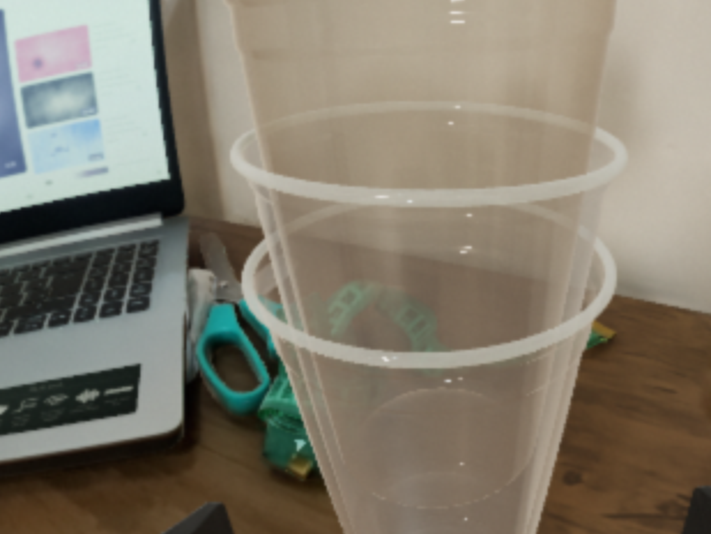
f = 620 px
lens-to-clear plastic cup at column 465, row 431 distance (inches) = 4
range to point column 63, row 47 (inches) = 16
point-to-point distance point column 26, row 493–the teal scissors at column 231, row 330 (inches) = 5
